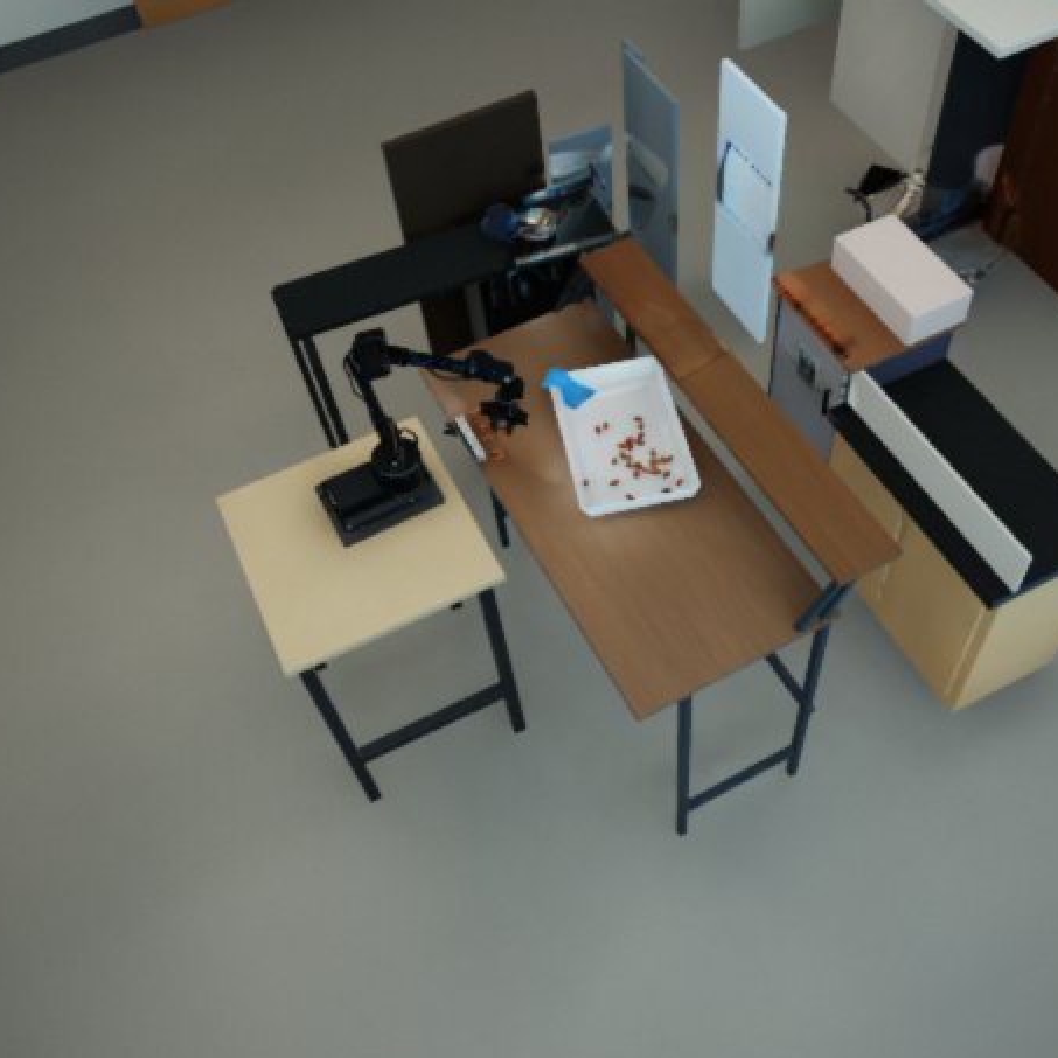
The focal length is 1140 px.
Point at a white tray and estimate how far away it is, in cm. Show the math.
Location: (582, 414)
Opposite edges: (565, 450), (677, 415)
Size in the image = √((677 − 565)² + (450 − 415)²) = 117 px
True size ≈ 24.4 cm
Distance = focal length × true size ÷ size in the image = 1140 × 24.4 ÷ 117 = 237.7 cm
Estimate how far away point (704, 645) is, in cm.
210.6
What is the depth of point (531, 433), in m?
2.42
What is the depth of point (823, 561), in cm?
204.9
